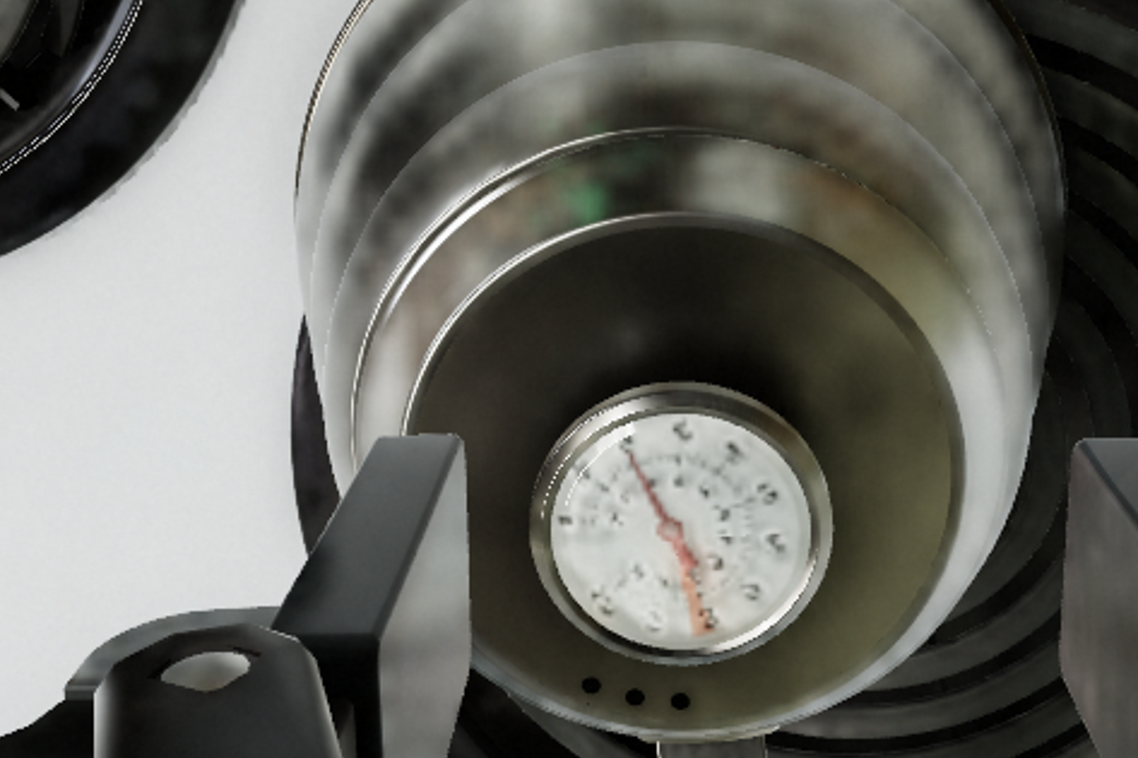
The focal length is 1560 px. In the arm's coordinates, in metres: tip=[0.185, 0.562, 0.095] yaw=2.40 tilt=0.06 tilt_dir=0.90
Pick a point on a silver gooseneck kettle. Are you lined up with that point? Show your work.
Silver gooseneck kettle: pixel (465, 80)
Spot straight below the gripper: (735, 312)
Gap right in the picture ≈ -0.037 m
Gap up in the picture ≈ 0.021 m
Picture right, in the arm's axes = (cos(yaw), sin(yaw)) = (cos(2.40), sin(2.40)) = (-0.737, 0.675)
Picture up, in the arm's axes = (-sin(yaw), cos(yaw)) = (-0.675, -0.737)
Move = gap right · picture right + gap up · picture up = -0.037 · (-0.737, 0.675) + 0.021 · (-0.675, -0.737) = (0.013, -0.040) m
Goal = tip + move = (0.185, 0.562) + (0.013, -0.040) = (0.198, 0.522) m
Length of the move = √(0.013² + (-0.040)²) = 0.042 m
Lined up (within 0.02 m)? 0.042 ≥ 0.02, so no
